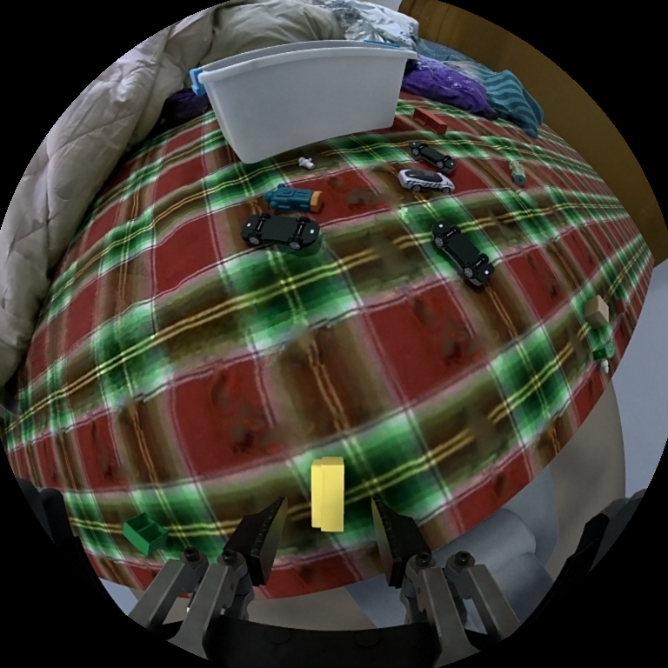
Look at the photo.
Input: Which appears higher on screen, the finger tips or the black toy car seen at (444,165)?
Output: The black toy car seen at (444,165).
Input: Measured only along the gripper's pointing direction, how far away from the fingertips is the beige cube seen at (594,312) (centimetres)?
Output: 2.3 centimetres.
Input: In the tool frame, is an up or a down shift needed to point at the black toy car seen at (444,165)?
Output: Up.
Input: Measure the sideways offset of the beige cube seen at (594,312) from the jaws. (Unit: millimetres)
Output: Right 294 millimetres.
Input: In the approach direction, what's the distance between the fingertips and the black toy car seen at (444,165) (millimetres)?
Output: 52 millimetres.
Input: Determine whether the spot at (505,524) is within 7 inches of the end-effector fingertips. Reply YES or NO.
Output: NO.
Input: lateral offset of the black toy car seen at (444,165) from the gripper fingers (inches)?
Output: Right 5.1 inches.
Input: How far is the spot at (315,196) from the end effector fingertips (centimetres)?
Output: 22.6 centimetres.
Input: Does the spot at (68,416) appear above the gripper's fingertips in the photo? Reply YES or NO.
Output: YES.
